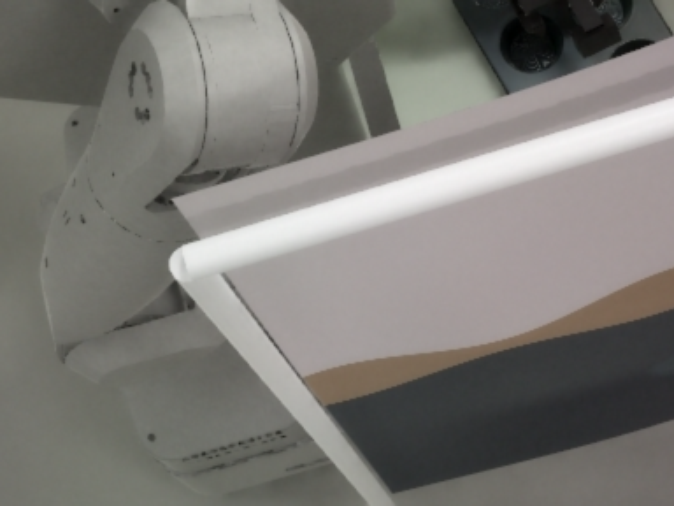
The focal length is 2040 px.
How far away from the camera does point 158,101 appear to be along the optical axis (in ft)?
4.464

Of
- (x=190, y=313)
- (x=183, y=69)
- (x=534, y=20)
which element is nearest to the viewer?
(x=183, y=69)

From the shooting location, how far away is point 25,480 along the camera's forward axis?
288.1 cm

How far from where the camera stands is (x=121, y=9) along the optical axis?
1.426 metres

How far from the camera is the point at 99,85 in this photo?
1691 mm

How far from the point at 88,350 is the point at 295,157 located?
0.362m

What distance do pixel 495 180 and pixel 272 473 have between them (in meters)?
1.631

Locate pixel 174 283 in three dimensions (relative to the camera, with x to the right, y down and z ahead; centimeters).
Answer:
(-14.2, 2.7, 177.5)

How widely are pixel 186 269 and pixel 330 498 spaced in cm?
169.7

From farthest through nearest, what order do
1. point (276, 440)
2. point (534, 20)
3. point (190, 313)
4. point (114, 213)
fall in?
point (276, 440) → point (534, 20) → point (190, 313) → point (114, 213)

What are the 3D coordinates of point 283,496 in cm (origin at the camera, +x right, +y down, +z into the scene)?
(-7.4, 33.8, 283.1)

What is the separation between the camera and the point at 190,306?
1.750 meters

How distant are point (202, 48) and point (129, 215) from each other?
179mm

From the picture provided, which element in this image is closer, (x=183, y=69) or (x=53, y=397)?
(x=183, y=69)

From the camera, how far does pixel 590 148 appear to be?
113.9 centimetres

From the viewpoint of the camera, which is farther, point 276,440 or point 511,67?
point 276,440

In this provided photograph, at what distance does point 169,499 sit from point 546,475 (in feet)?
1.728

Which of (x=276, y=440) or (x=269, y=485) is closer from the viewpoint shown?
(x=276, y=440)

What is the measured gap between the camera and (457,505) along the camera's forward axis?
2799 mm

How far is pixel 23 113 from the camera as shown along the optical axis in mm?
3017

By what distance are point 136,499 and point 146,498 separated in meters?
0.015

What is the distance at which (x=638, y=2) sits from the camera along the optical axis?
7.006 ft

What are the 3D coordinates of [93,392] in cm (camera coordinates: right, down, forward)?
(-34.6, 19.9, 290.0)
